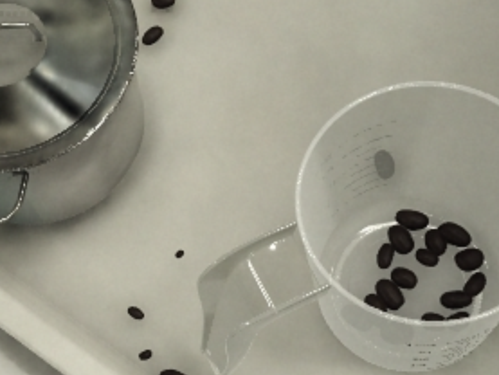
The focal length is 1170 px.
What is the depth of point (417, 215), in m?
0.446
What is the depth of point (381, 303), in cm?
43.6
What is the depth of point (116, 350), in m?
0.450
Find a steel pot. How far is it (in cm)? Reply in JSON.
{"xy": [29, 193], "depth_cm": 43.9}
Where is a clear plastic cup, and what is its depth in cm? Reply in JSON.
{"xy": [415, 145], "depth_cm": 41.3}
